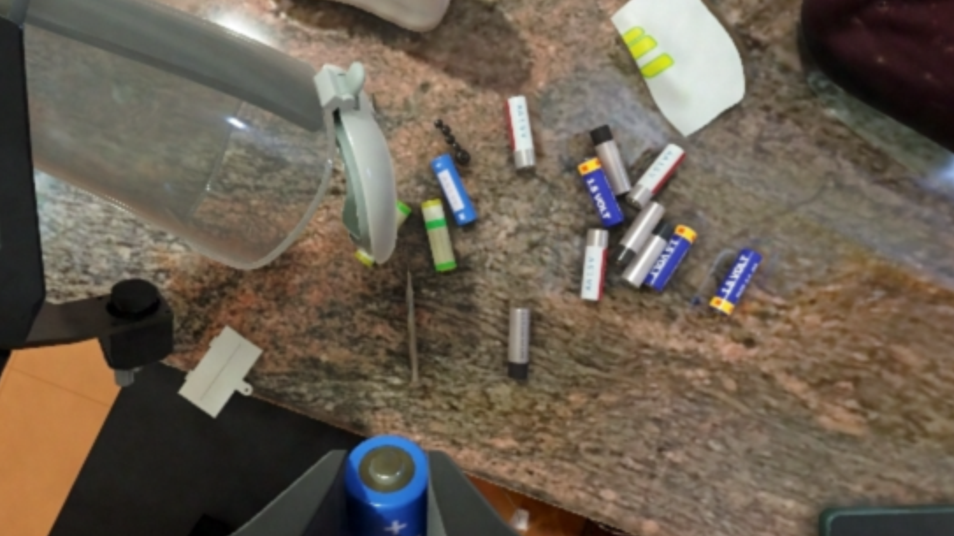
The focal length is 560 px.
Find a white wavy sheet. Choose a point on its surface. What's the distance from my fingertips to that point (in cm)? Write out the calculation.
Where the fingertips would meet: pixel (388, 483), depth ≈ 9.6 cm
White wavy sheet: pixel (701, 62), depth ≈ 40.3 cm
Ahead = object depth - fingertip depth = 40.3 - 9.6 = 30.7 cm
Right of the fingertips ≈ 21.3 cm
Down from the fingertips ≈ -17.1 cm
Total distance = √(ahead² + right² + down²) = √(30.7² + 21.3² + (-17.1)²) = 41.1 cm
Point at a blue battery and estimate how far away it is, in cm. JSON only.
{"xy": [376, 515], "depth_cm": 8.5}
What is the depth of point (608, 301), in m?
0.406
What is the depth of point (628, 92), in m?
0.408
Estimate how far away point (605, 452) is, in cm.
40.5
